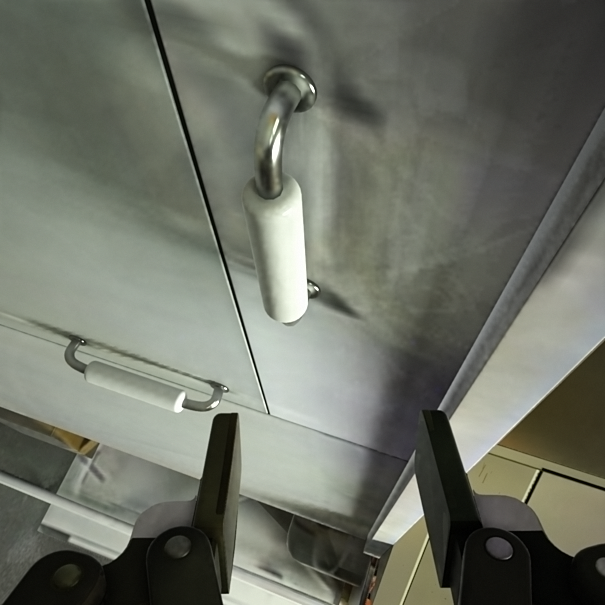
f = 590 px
Query: is the camera less than 0.09m away from point column 214, row 36
Result: no
Query: is the camera less than 0.092m away from point column 185, row 148
Result: no
Query: is the camera less than 0.1m away from point column 271, row 212
Result: no
